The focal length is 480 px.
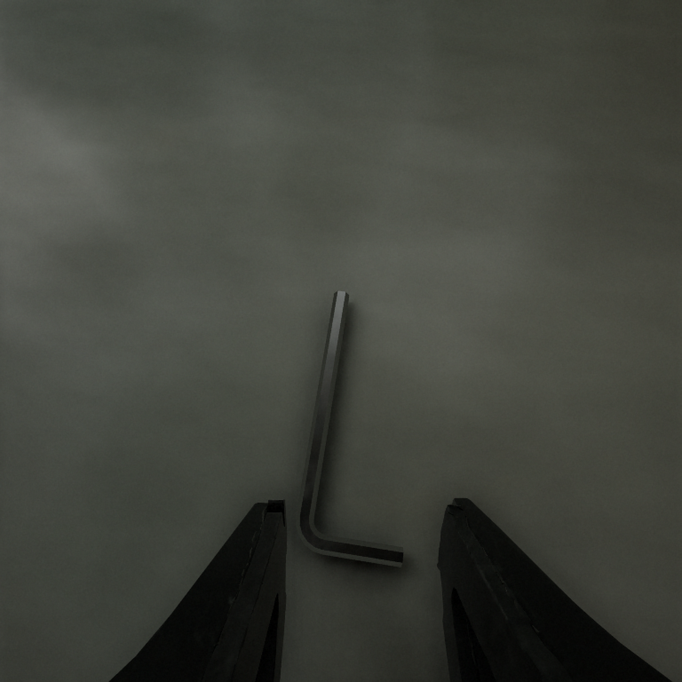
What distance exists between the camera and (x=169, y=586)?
0.104 metres

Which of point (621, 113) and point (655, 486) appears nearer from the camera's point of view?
point (655, 486)

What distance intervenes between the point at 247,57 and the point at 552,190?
107 mm

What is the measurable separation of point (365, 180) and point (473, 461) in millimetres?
84

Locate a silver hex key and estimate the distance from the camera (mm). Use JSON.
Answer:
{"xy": [327, 385], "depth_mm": 115}

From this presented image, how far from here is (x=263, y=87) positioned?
0.155 meters

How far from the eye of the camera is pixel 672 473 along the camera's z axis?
0.113 meters

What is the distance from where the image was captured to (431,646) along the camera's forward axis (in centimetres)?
10.0

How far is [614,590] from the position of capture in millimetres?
104

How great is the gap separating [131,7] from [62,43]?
27mm

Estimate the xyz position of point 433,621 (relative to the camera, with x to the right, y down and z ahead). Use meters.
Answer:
(0.020, 0.059, 0.102)

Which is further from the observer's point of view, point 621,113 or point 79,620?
point 621,113

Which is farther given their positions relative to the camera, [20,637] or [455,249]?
[455,249]

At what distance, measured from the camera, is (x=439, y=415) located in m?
0.117

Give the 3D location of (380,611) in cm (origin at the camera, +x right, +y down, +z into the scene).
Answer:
(0.8, 5.7, 10.2)

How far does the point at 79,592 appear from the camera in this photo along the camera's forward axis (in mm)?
103

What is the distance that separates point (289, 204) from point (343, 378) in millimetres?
54

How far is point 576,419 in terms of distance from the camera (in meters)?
0.117
